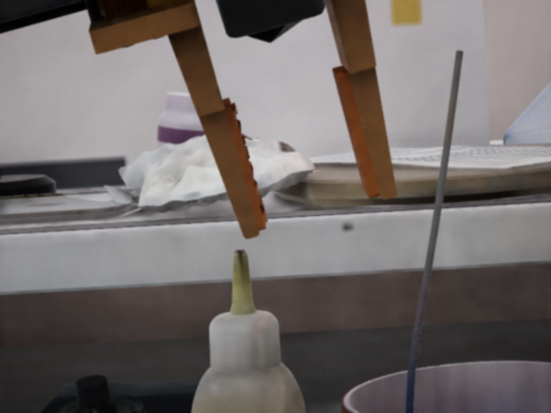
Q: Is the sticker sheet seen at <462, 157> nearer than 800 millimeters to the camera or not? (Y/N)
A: Y
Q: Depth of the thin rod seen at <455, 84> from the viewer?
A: 547 millimeters
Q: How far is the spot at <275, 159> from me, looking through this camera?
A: 584 millimeters
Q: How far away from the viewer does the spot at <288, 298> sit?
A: 929 millimeters
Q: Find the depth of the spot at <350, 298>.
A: 927 millimeters
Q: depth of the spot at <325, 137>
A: 736 millimeters
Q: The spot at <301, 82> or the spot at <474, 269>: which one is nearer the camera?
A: the spot at <301, 82>
